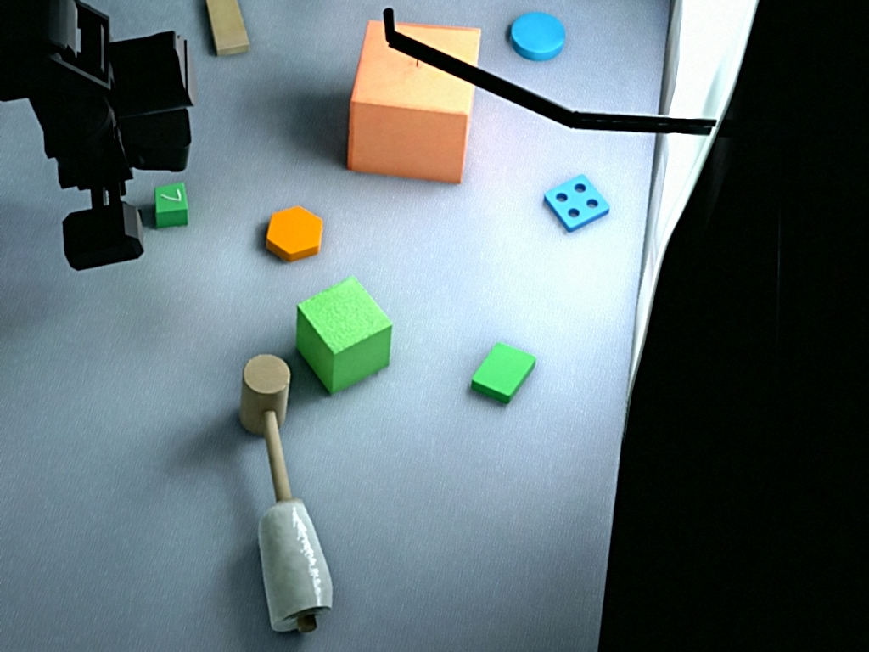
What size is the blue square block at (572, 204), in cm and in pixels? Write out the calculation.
Real size ~ 4.6 cm
Edges: (554, 214), (598, 191)
Size in pixels = sqrt((598 - 554)**2 + (214 - 191)**2) = 50 px
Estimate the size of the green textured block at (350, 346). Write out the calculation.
Real size ~ 8.3 cm
Edges: (321, 292), (366, 376)
Size in pixels = sqrt((366 - 321)**2 + (376 - 292)**2) = 95 px
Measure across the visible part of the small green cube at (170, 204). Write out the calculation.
Real size ~ 3.6 cm
Edges: (168, 185), (173, 226)
Size in pixels = sqrt((173 - 168)**2 + (226 - 185)**2) = 41 px
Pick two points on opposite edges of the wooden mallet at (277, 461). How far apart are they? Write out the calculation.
Real size ~ 23.7 cm
Edges: (259, 354), (306, 632)
Size in pixels = sqrt((306 - 259)**2 + (632 - 354)**2) = 282 px
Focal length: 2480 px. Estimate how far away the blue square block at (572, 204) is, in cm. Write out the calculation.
Distance = focal length * real size / size in pixels = 2480 * 4.6 / 50 = 228.2 cm
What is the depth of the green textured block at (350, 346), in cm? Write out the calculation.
Distance = focal length * real size / size in pixels = 2480 * 8.3 / 95 = 216.7 cm
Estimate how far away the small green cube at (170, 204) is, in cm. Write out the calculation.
Distance = focal length * real size / size in pixels = 2480 * 3.6 / 41 = 217.8 cm
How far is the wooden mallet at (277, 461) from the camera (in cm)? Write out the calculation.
Distance = focal length * real size / size in pixels = 2480 * 23.7 / 282 = 208.4 cm
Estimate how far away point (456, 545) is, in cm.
200.4
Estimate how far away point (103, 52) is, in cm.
192.9
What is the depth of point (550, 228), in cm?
219.6
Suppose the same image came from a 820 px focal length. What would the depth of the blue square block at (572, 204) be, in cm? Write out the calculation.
Distance = focal length * real size / size in pixels = 820 * 4.6 / 50 = 75.4 cm
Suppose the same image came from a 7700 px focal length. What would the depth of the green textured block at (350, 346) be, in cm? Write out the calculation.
Distance = focal length * real size / size in pixels = 7700 * 8.3 / 95 = 672.7 cm
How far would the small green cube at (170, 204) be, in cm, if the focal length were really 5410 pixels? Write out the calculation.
Distance = focal length * real size / size in pixels = 5410 * 3.6 / 41 = 475.0 cm
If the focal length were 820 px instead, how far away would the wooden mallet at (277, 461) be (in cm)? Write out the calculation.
Distance = focal length * real size / size in pixels = 820 * 23.7 / 282 = 68.9 cm
